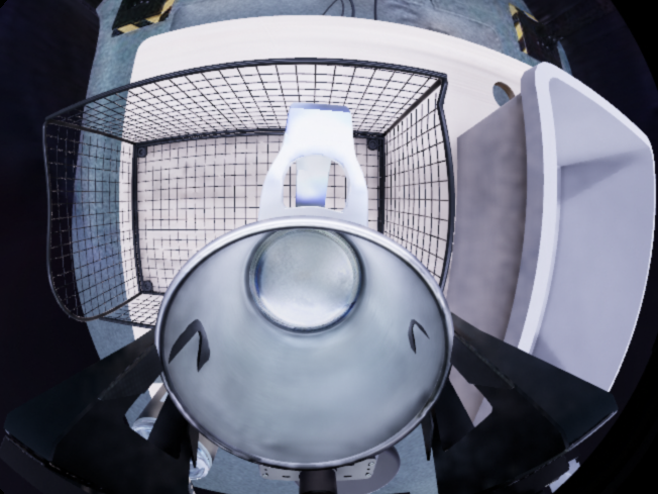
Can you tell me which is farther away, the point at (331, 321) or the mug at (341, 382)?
The point at (331, 321)
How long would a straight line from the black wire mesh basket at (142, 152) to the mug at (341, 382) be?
About 0.35 m
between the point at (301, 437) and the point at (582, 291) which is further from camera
The point at (582, 291)
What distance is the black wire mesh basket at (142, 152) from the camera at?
About 0.28 m
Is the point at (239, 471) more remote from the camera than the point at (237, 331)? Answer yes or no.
Yes
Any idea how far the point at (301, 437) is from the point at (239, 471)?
About 1.65 m
